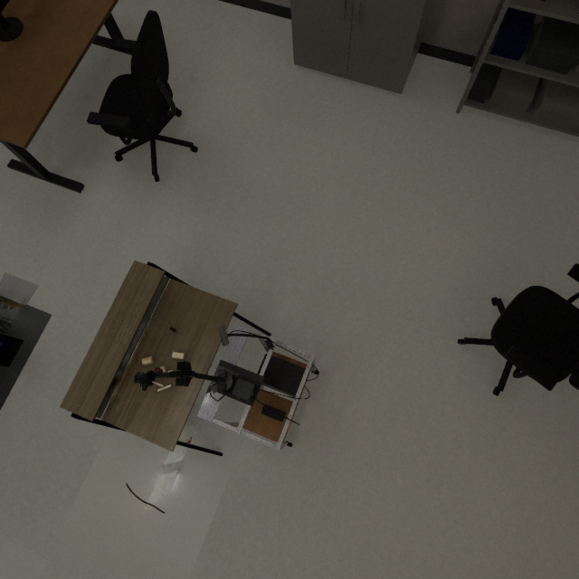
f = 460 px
[request] From where this photo was taken, how far away is the surface at (147, 125)?
[reply] 3.08 m.
[request] Which one is less deep in the scene, the surface at (163, 111) or the surface at (185, 299)?
[reply] The surface at (185, 299).
[request] If I'm looking through this camera, how far away is the surface at (263, 416)?
[reply] 2.80 m.
[request] In this picture, how far from the camera is the surface at (153, 267)?
[reply] 2.38 m.
